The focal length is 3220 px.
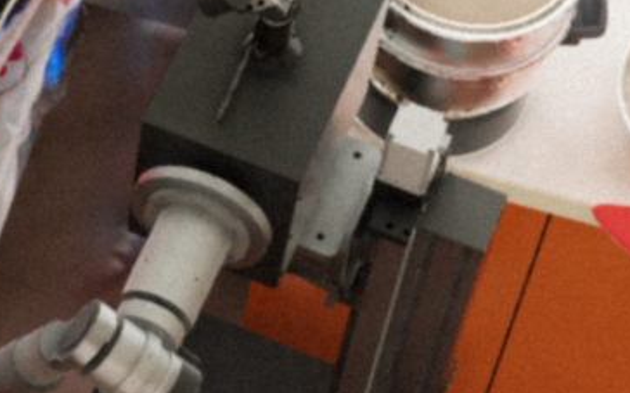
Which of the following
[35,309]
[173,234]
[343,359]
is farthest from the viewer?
[35,309]

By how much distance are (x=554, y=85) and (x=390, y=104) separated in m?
0.257

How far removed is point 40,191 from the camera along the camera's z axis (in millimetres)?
4905

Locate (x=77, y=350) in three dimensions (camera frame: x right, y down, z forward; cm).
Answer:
(-24.1, 15.6, 326.3)

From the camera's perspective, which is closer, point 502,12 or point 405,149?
point 405,149

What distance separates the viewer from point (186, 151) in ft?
11.104

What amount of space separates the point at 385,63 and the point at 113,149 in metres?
1.067

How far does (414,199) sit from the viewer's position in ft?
11.532

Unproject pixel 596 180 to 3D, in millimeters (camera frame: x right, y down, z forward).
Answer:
(360, -20, 4137)

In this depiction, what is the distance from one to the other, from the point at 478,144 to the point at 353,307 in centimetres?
53.4

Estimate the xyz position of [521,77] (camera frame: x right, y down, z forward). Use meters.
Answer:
(0.255, -0.148, 3.986)

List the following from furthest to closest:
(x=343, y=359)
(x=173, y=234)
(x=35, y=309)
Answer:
(x=35, y=309) → (x=343, y=359) → (x=173, y=234)

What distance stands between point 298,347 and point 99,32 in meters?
0.702

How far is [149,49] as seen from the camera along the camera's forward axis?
506.2cm

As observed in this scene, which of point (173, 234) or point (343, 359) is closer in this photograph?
point (173, 234)

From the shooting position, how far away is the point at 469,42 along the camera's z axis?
3873 millimetres

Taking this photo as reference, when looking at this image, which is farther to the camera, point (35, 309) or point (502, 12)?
point (35, 309)

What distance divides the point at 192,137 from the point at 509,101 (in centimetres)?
76.5

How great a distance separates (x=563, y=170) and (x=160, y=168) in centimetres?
90.1

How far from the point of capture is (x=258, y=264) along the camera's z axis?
3.514 metres

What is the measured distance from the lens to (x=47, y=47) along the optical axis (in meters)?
4.184

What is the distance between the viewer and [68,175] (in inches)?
193.89

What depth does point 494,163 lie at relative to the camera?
13.558 ft
